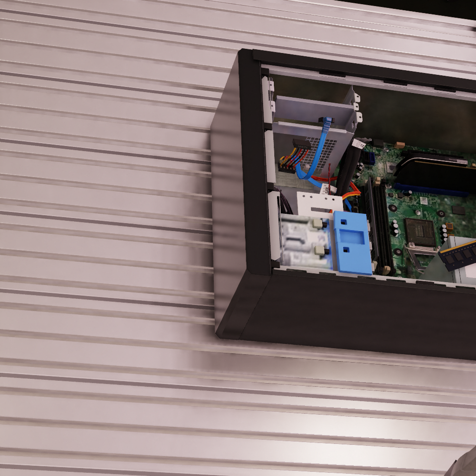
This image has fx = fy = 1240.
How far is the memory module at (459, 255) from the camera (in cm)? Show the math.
Physical span ≈ 3.1 cm
Endpoints: (456, 245), (463, 267)
Apparent span = √((463 - 456)² + (267 - 245)²) = 23 px
Distance from the camera = focal length · physical span / apparent span = 1240 · 3.1 / 23 = 167.1 cm
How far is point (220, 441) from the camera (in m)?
1.56
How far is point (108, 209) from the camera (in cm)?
171.2
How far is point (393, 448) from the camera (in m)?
1.62
